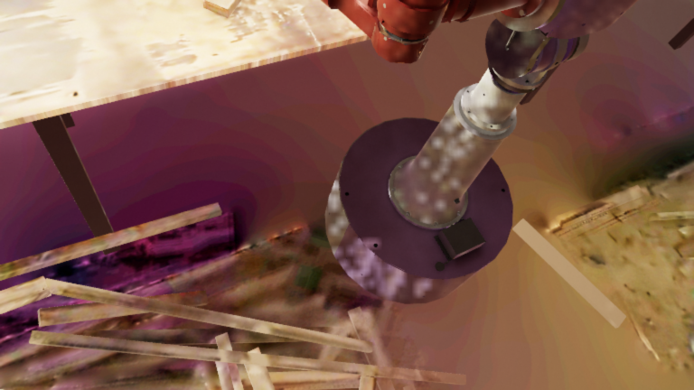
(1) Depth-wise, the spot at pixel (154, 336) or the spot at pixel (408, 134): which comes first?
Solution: spot at pixel (154, 336)
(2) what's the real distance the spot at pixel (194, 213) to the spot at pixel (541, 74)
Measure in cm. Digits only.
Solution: 89
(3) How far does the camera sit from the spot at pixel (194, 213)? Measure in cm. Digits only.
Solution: 137
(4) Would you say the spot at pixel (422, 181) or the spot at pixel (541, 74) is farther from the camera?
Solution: spot at pixel (422, 181)
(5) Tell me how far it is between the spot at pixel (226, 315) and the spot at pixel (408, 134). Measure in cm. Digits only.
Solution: 81
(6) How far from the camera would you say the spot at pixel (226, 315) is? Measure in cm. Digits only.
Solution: 136
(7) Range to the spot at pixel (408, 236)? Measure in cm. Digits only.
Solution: 155
